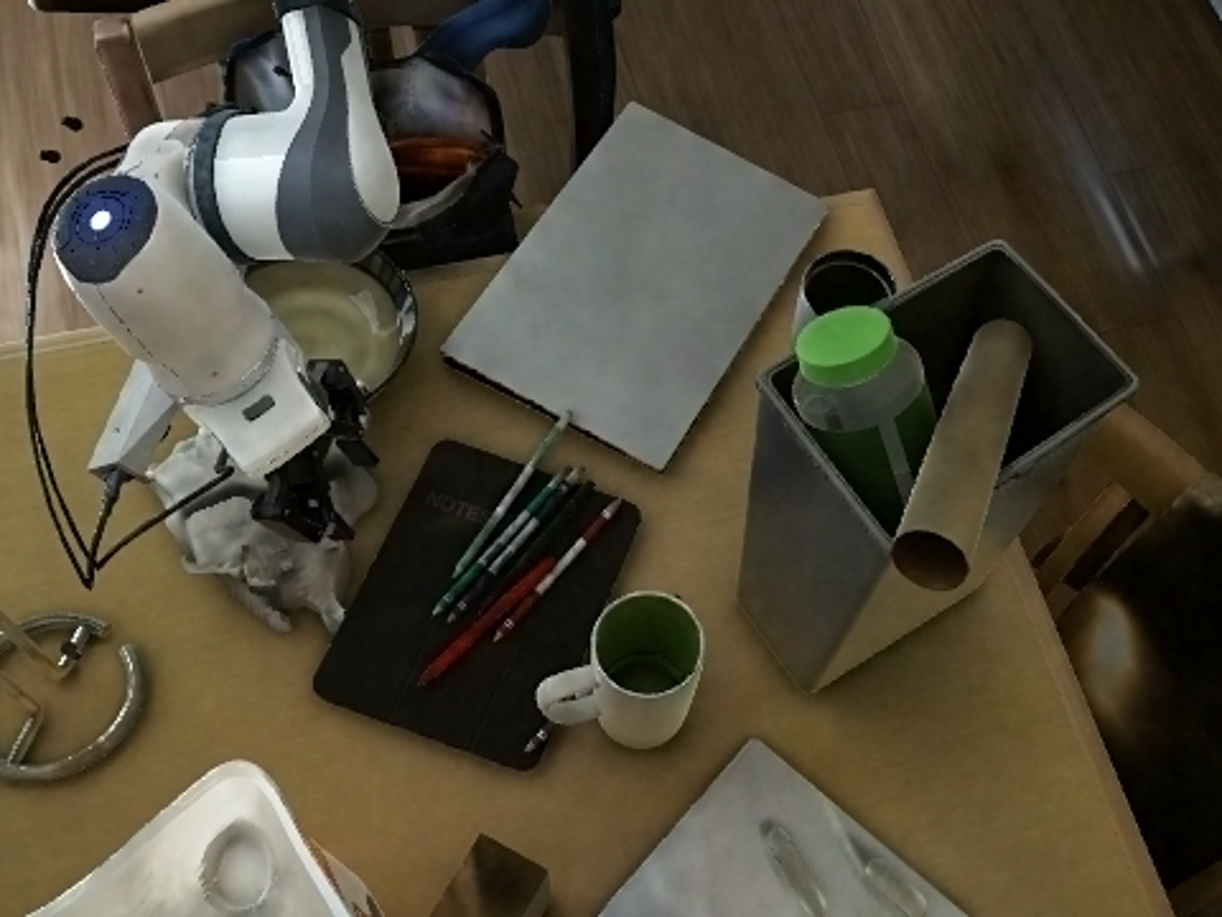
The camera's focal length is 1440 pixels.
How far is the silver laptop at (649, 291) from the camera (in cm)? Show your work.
Actual span ≈ 23.0 cm
Edge pixels: (537, 221), (740, 349)
Apparent span = √((740 - 537)² + (349 - 221)²) = 240 px
Distance = focal length · actual span / apparent span = 1440 · 23.0 / 240 = 138.0 cm
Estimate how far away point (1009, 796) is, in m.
1.195
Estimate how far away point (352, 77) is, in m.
0.937
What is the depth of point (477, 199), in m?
1.363
